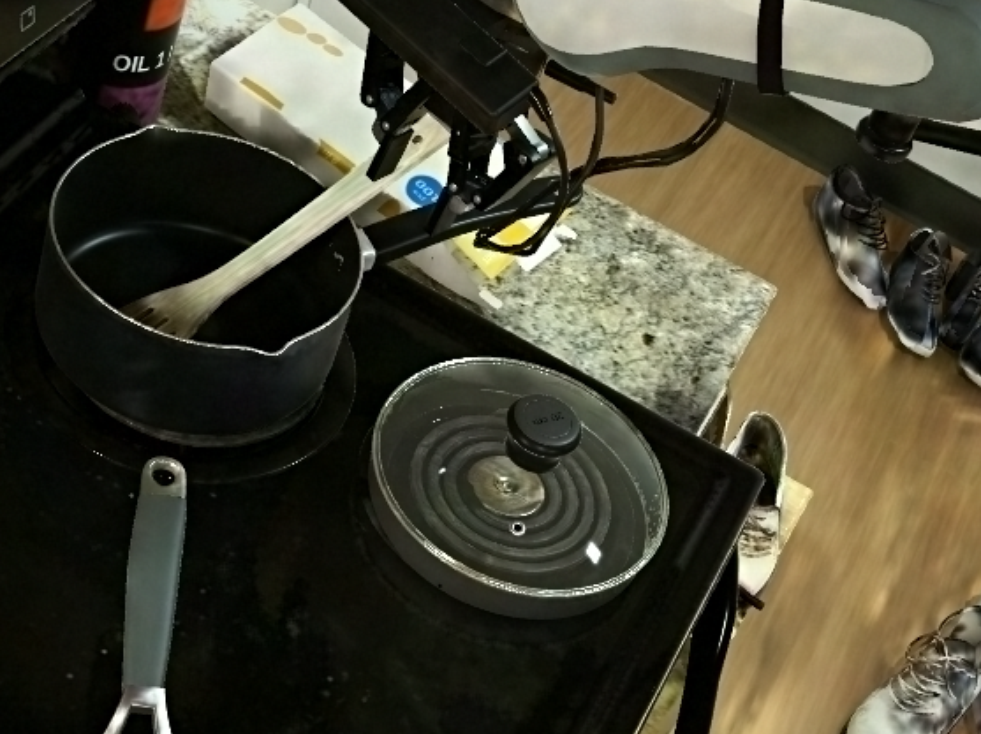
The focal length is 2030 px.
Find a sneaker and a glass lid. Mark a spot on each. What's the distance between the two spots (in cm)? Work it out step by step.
Sneaker: pixel (899, 720), depth ≈ 249.1 cm
Glass lid: pixel (471, 442), depth ≈ 133.5 cm
Offset in the image plane ≈ 63.9 cm
Depth offset = 249.1 − 133.5 = 115.6 cm
Straight-line distance = √(offset in the image plane² + depth offset²) = √(63.9² + 115.6²) = 132.1 cm
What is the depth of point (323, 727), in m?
1.200
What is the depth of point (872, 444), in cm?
293.9
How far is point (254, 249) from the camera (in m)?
1.350
